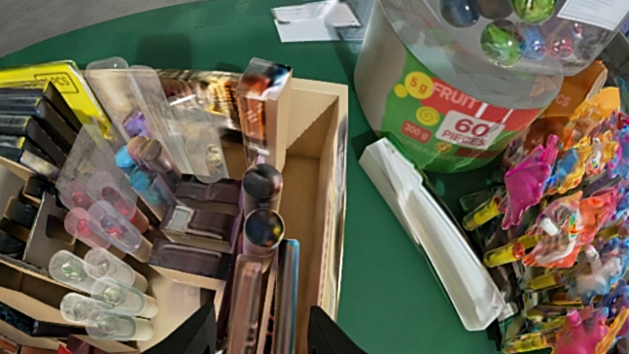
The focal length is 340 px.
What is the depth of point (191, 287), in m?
0.241
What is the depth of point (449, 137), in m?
0.231
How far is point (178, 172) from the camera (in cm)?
21.1
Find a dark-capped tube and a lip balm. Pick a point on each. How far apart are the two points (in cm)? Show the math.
Dark-capped tube: at (263, 230), depth ~ 15.3 cm
Lip balm: at (127, 235), depth ~ 19.8 cm
Offset in the image plane ~ 8.4 cm
Depth offset = 19.8 - 15.3 = 4.5 cm
Total distance = sqrt(offset in the image plane**2 + depth offset**2) = sqrt(8.4**2 + 4.5**2) = 9.5 cm
